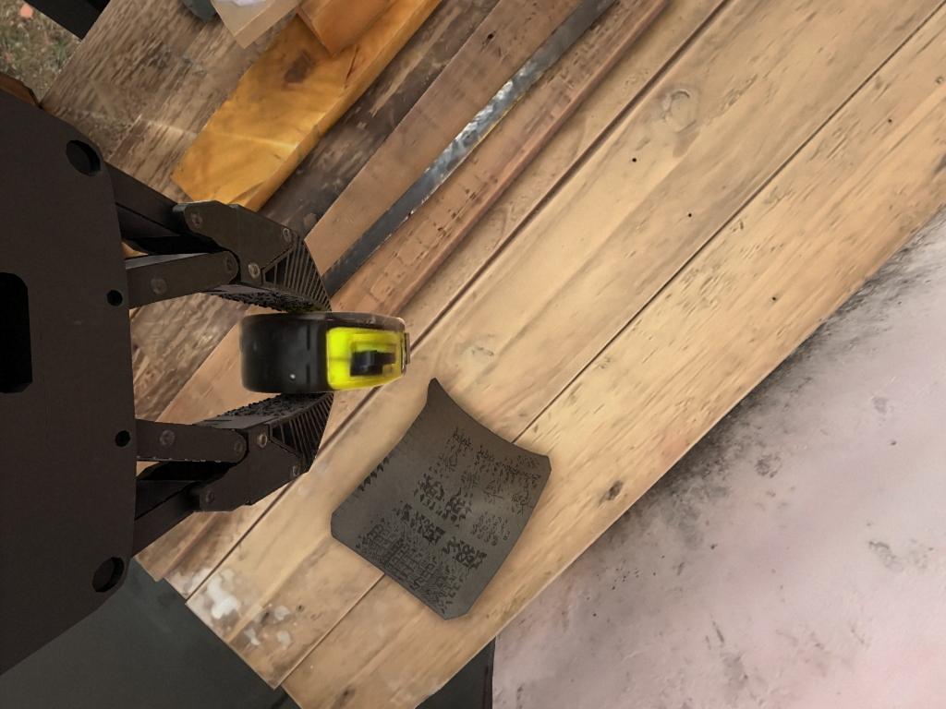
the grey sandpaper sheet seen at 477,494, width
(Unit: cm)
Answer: I'd say 10.9 cm.
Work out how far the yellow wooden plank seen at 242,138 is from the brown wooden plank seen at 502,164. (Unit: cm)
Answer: Approximately 18.2 cm.
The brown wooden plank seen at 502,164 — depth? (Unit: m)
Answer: Close to 0.257 m.
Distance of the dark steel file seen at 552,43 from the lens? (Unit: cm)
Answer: The depth is 24.7 cm.
